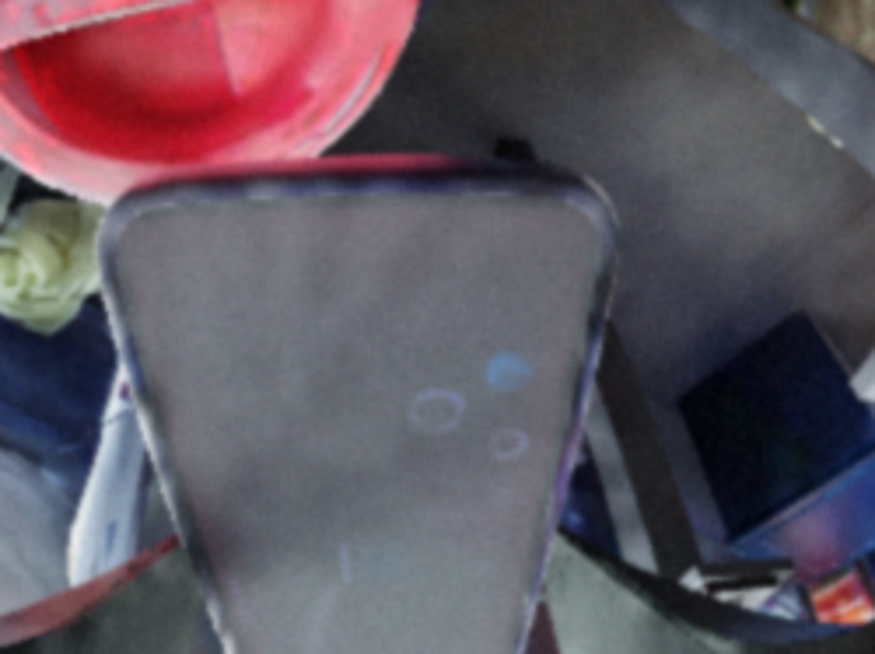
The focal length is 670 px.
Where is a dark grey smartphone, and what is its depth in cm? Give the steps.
Position in the image: (425, 442)
Edge pixels: (147, 446), (580, 431)
Apparent span = √((580 − 147)² + (446 − 431)²) = 433 px
Real span ≈ 7.8 cm
Depth = focal length × real span ÷ apparent span = 670 × 7.8 ÷ 433 = 12.1 cm
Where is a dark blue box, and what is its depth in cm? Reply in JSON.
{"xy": [796, 431], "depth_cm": 135.0}
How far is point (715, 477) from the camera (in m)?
1.492
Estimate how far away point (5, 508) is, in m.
0.475
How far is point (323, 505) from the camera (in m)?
0.126
